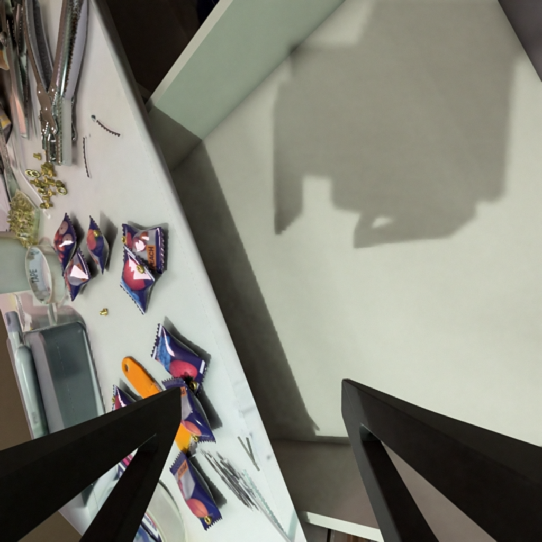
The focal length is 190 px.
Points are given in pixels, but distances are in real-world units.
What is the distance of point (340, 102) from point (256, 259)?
169 mm

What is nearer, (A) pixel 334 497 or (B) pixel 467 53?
(B) pixel 467 53

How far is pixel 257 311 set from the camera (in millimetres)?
234

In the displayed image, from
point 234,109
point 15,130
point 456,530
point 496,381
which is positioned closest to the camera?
point 456,530

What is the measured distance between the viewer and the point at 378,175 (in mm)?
163

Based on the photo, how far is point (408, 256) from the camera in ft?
0.528

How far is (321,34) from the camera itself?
0.169 metres

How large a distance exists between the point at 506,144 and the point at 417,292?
11.6 cm

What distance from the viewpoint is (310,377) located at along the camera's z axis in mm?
214

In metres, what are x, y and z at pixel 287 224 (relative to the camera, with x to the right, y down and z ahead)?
(0.018, -0.051, 0.204)

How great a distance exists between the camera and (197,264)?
0.155 m

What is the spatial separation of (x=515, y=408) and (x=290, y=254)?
8.48 inches

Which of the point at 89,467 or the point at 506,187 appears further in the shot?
the point at 506,187

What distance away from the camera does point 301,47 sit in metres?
0.177

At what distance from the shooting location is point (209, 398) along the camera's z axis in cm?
15.5

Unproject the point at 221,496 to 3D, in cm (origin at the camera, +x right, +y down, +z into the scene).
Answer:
(-4.3, 19.6, 16.3)

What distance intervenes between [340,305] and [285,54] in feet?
0.818
